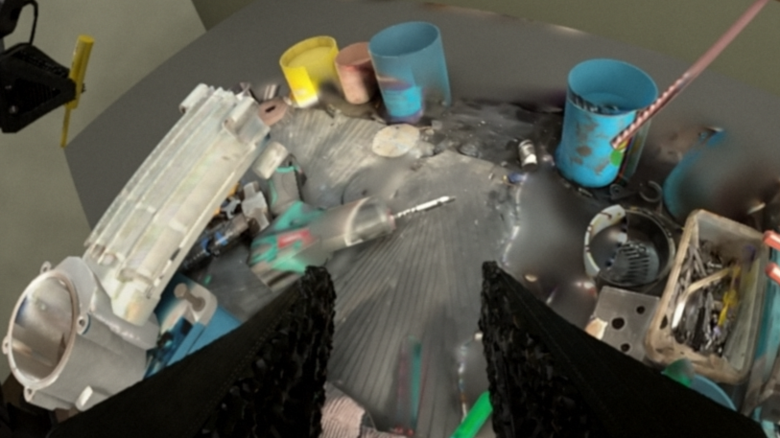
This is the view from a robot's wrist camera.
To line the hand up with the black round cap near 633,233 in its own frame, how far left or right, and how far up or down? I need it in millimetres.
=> 249 millimeters right, then 161 millimeters down
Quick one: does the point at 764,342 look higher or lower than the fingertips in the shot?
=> lower
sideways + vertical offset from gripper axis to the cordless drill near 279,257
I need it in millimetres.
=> 144 millimeters left, then 200 millimeters down
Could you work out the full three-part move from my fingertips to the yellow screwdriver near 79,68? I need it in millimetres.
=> 281 millimeters left, then 41 millimeters up, then 177 millimeters forward
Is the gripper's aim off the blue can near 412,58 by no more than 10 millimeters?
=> no
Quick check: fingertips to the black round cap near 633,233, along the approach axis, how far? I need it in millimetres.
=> 225 millimeters
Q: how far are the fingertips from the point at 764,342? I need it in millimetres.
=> 346 millimeters
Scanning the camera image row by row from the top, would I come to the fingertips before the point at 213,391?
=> yes
